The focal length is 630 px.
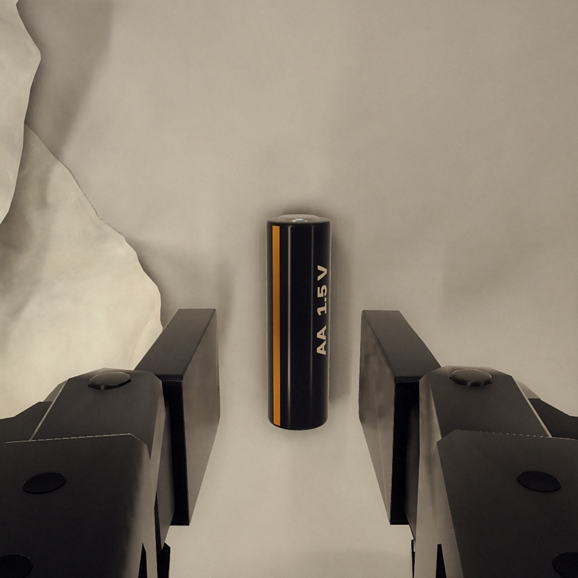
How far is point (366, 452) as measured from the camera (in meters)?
0.161

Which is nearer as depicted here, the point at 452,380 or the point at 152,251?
the point at 452,380

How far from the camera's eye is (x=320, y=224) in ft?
0.441

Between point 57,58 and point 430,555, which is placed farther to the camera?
point 57,58

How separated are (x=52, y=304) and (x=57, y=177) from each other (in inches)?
1.15

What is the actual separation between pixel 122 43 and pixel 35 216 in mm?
44

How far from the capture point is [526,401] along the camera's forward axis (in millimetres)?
65

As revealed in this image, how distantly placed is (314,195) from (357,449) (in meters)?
0.066

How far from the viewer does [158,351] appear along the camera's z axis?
0.089m

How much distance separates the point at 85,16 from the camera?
137 mm

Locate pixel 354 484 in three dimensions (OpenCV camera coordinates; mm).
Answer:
(17, 51, 163)

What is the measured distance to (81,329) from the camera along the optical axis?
5.63 inches

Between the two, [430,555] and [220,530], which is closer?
[430,555]

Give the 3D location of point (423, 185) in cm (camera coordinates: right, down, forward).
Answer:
(3.1, -2.4, 14.6)

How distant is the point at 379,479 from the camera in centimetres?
9.3

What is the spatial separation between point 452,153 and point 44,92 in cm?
9.4

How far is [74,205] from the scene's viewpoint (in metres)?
0.146
